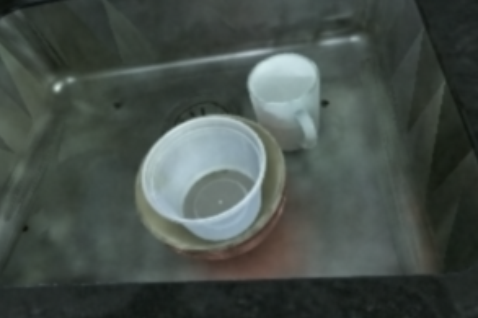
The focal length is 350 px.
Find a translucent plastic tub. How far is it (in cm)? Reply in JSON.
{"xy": [178, 178], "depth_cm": 38.2}
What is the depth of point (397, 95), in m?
0.41
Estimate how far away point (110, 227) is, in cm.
44.0
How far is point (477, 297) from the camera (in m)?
0.19
